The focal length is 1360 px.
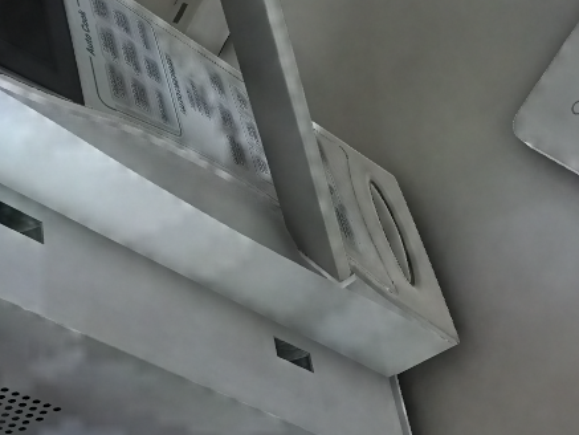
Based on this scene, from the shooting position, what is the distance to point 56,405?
1.575 feet

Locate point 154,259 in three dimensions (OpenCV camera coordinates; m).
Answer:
(-0.049, 0.015, 0.497)

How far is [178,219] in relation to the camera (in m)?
0.479

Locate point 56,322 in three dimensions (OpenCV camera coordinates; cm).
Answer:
(-7.5, 3.4, 43.5)

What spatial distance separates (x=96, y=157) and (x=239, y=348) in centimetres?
11.0

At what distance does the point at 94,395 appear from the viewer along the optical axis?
18.85 inches

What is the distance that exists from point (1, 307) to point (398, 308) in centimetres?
19.4

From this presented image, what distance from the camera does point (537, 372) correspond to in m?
0.580

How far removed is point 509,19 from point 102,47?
256 mm

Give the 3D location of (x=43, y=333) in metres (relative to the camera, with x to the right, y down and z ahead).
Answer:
(-0.080, 0.038, 0.439)

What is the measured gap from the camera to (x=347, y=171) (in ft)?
1.962

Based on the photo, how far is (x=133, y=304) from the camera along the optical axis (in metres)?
0.474

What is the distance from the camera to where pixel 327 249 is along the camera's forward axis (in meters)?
0.494

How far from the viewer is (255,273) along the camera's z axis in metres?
0.516

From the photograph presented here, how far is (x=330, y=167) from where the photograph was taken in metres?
0.584
